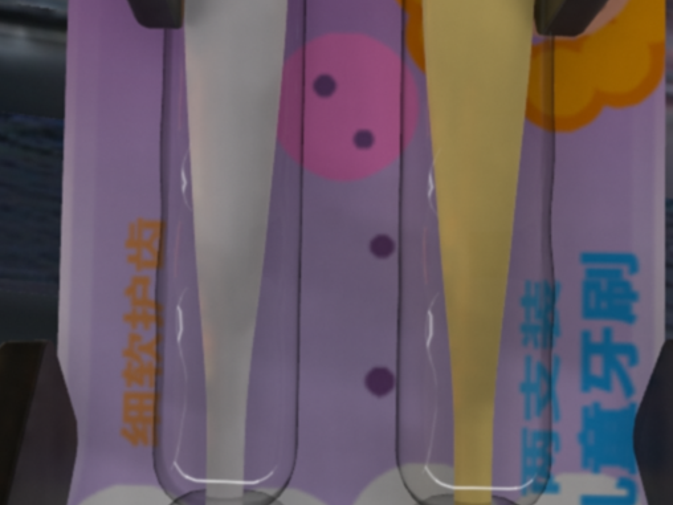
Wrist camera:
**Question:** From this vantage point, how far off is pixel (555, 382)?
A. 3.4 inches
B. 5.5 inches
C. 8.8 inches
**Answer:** B

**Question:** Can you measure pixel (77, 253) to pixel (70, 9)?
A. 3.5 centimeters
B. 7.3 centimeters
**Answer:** A

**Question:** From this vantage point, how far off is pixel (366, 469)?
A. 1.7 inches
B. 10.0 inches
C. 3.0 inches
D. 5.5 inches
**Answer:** D

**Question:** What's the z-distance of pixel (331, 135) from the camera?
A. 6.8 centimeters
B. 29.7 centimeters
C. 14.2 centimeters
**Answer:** C

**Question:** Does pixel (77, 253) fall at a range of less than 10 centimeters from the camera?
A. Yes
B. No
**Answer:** B

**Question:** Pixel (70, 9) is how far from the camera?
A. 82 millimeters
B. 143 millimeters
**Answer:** B

